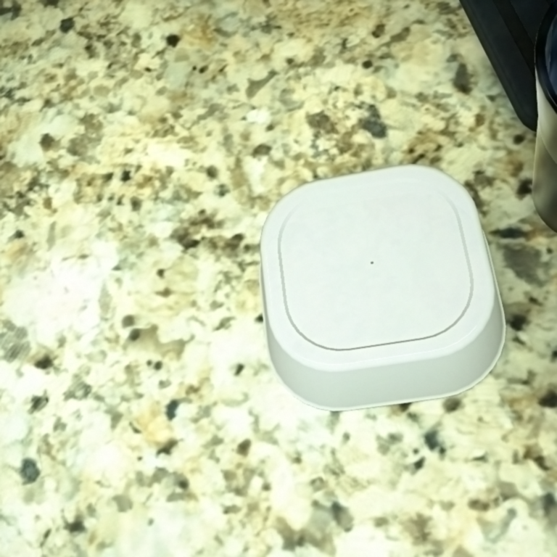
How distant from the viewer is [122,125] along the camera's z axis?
0.992 ft

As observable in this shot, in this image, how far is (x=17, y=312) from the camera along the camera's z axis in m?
0.28

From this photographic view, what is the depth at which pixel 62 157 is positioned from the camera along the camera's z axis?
303 mm

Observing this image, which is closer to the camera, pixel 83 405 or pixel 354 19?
pixel 83 405

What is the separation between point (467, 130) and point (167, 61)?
0.14 m

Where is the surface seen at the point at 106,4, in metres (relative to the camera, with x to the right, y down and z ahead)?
(-0.086, -0.137, 0.327)

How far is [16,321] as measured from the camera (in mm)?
280

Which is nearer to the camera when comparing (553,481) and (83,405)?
(553,481)

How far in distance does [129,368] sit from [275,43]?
16.1 cm

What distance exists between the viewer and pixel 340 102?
0.29m

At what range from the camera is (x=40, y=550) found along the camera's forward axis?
0.25 metres

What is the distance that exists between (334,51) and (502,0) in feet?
0.24

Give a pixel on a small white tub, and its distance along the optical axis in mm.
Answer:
(333, 349), 209 mm

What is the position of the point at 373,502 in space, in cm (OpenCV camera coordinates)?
(3.4, 7.9, 23.2)

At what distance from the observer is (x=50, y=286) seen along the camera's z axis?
0.28 meters

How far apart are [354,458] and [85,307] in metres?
0.13

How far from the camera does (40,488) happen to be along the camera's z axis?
25.6 cm

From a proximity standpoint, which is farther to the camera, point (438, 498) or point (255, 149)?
point (255, 149)
